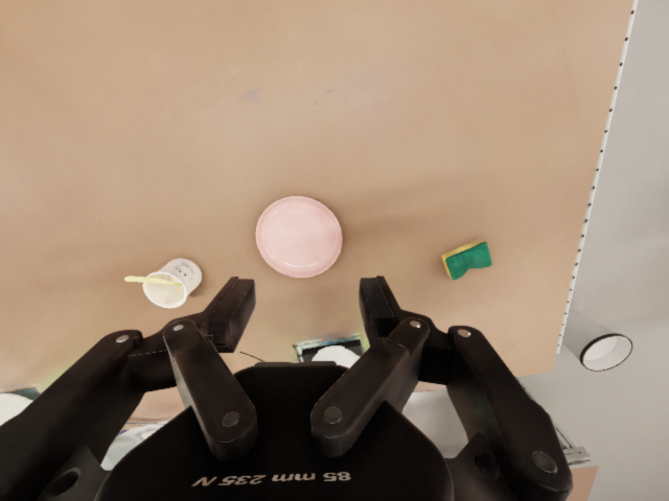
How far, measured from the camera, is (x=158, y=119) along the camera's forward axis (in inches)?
20.00

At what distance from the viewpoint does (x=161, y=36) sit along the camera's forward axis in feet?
1.50

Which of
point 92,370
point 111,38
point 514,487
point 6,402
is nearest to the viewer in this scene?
point 514,487

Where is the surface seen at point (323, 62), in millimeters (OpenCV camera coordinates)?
(-21, -356, 474)

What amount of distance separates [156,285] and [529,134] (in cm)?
89.3

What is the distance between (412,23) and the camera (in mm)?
454

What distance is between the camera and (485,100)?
1.647 ft

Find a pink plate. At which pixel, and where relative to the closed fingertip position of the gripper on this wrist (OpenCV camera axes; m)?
(286, 223), offset (-0.094, -0.085, 0.415)

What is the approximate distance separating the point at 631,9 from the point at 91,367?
856 millimetres

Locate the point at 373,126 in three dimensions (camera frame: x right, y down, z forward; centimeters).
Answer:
(8.1, -25.5, 51.8)

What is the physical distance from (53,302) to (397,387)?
0.97 metres

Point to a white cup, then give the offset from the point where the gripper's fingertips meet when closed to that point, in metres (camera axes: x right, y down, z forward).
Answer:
[156,294], offset (-0.397, 0.081, 0.409)

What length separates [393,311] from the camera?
0.13m

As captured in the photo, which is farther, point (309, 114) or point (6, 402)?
point (6, 402)

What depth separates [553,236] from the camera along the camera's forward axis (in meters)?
0.62

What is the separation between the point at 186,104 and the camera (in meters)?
0.50

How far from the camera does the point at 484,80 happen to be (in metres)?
0.49

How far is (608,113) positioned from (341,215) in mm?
585

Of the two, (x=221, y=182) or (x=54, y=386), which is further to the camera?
(x=221, y=182)
